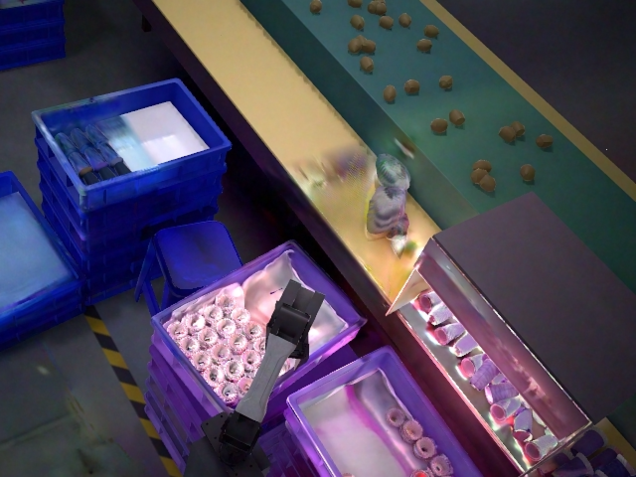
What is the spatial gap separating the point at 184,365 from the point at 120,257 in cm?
72.5

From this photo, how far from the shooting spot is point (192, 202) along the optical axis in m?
2.423

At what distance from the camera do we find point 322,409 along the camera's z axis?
79.66 inches

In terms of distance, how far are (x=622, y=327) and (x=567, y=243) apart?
0.853 feet

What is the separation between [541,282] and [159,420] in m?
1.314

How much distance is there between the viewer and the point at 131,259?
97.09 inches

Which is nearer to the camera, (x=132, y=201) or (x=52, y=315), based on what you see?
(x=132, y=201)

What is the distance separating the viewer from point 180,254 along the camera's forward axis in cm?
228.3

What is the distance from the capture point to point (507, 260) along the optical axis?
5.486ft

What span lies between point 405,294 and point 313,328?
427 mm

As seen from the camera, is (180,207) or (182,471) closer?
(182,471)

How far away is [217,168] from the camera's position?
2369 mm

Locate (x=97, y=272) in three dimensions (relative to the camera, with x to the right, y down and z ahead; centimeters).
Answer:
(-79.4, 12.4, 239.7)

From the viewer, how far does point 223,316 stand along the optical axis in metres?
2.098

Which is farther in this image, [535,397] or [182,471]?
[182,471]

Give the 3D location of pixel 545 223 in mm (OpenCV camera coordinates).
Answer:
(614, -42, 1797)

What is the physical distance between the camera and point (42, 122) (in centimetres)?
216.2
